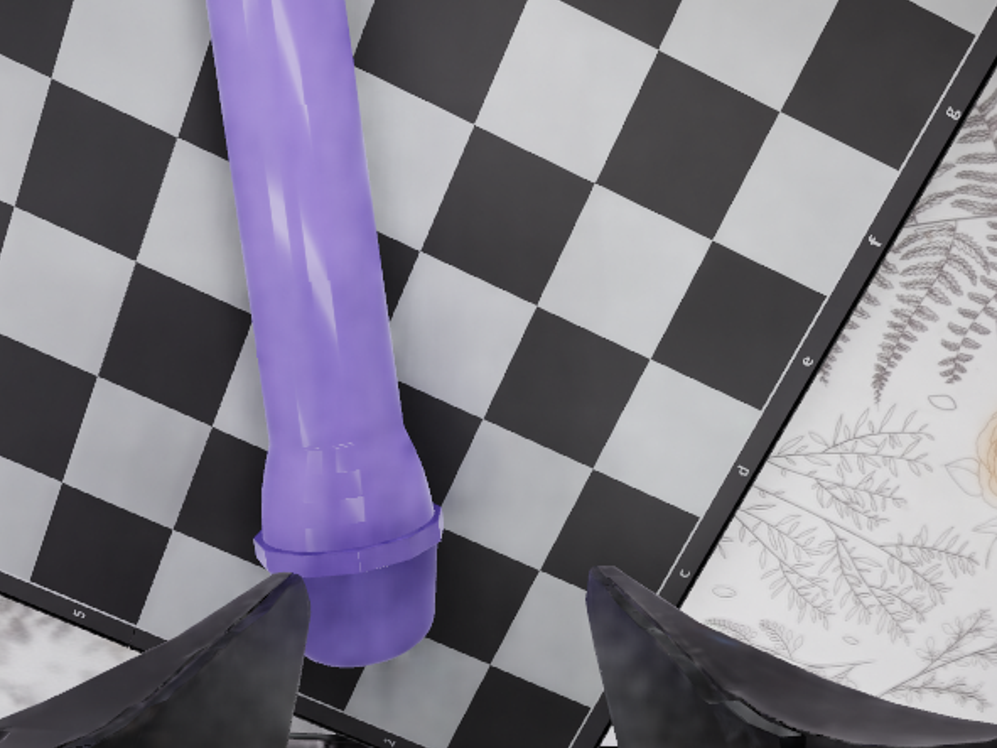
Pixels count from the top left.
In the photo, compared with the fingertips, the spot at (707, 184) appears higher.
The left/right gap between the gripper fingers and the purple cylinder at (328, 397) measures 2.7 cm to the left.
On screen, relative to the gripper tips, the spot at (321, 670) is lower.
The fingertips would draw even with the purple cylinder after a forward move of 4.9 cm.
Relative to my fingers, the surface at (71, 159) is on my left.
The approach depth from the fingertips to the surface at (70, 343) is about 9.2 cm.
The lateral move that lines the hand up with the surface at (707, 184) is 7.3 cm to the right.
